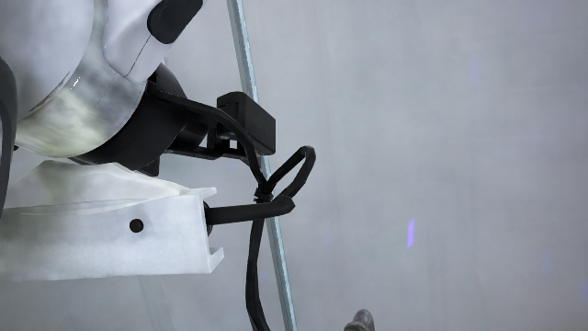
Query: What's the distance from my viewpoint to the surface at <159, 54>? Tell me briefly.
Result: Maybe 23.5 centimetres.
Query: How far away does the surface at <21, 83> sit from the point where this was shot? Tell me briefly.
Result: Close to 17.9 centimetres.
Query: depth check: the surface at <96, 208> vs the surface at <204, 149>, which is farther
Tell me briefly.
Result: The surface at <204, 149> is more distant.
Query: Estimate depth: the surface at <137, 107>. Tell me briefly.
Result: About 24.7 centimetres.
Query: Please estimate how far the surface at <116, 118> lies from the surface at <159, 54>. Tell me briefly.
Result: Looks like 3.7 centimetres.
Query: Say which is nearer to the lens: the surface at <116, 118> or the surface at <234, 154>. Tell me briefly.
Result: I'd say the surface at <116, 118>.
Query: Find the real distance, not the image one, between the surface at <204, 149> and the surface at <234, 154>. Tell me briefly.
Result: Roughly 2.4 centimetres.
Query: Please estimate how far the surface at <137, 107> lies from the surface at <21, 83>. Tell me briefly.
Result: Just about 7.1 centimetres.
